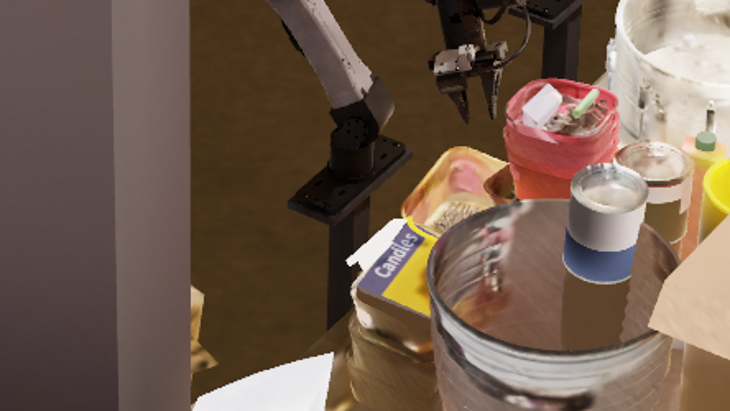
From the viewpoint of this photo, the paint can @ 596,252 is 15 feet away.
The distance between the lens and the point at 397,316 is 15 feet.
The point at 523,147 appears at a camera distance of 15 feet.
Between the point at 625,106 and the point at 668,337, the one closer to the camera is the point at 668,337.
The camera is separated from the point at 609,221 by 15 feet.
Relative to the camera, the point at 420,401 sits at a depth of 15 feet.
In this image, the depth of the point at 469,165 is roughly 16 feet.
